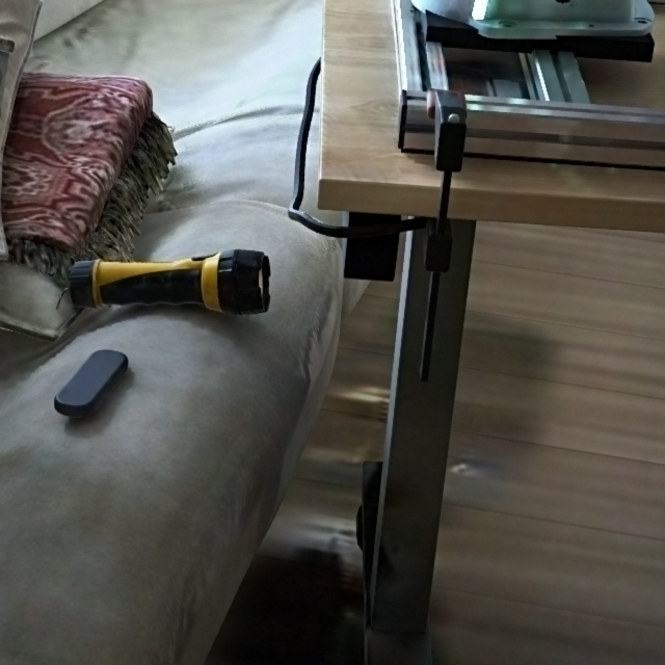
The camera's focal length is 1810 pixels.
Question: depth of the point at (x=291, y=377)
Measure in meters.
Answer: 1.87m

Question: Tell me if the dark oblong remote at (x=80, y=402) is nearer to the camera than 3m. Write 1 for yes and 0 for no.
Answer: 1

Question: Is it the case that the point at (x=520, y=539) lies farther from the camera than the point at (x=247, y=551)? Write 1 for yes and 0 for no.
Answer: 1

